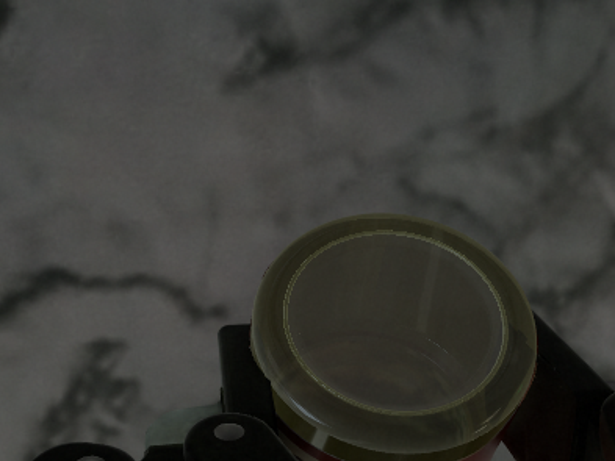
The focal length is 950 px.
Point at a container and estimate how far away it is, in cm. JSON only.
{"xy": [360, 347], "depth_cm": 14.7}
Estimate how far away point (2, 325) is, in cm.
22.9
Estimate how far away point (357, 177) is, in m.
0.219
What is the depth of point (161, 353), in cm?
23.4
